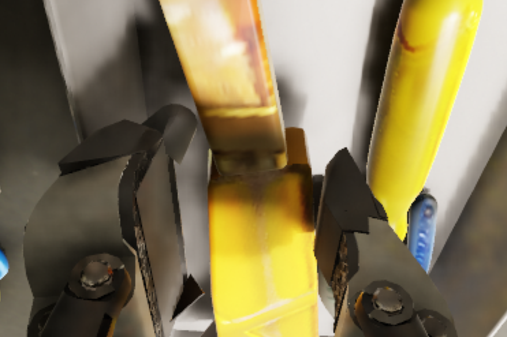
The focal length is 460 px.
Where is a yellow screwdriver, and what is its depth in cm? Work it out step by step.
Pixel: (417, 98)
Endpoints: (382, 87), (452, 107)
Apparent size = sqrt((452 - 382)^2 + (107 - 87)^2) = 73 px
Physical size: about 1.9 cm
Depth = focal length * physical size / apparent size = 460 * 1.9 / 73 = 12.0 cm
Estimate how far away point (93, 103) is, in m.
0.11
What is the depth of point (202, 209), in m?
0.17
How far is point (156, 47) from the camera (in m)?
0.13
